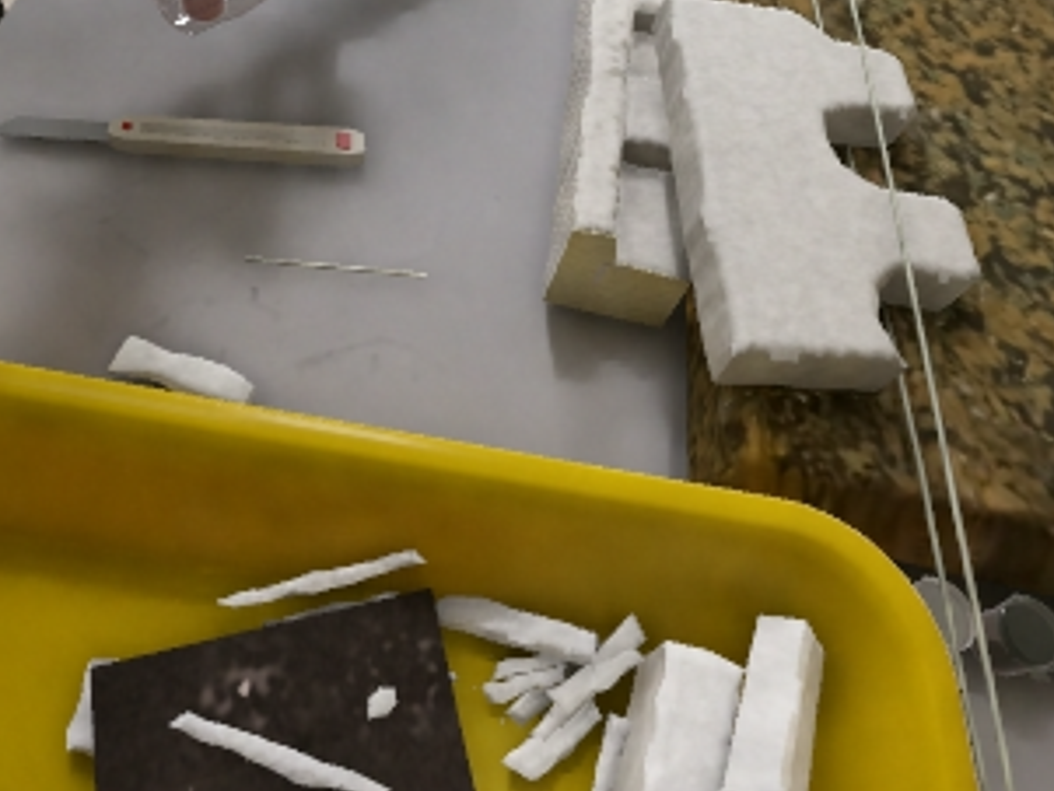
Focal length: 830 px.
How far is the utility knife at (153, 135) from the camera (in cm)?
32.6
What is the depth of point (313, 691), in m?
0.234
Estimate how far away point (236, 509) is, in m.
0.241
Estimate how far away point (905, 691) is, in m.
0.230
